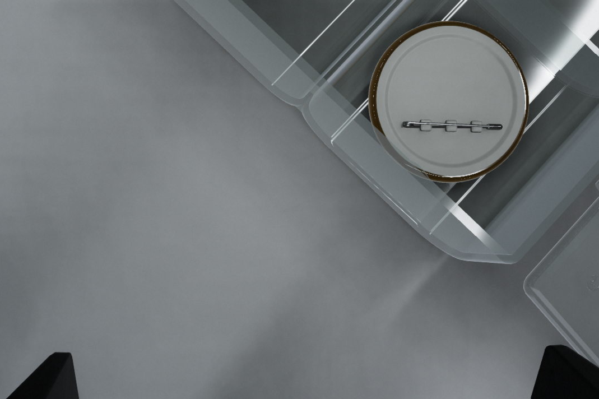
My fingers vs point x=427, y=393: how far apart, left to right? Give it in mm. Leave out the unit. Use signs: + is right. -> 41
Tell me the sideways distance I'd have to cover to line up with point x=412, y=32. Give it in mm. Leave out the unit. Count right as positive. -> 36
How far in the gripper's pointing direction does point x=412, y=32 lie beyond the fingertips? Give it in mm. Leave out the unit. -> 110
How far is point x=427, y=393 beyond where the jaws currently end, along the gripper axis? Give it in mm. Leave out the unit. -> 59
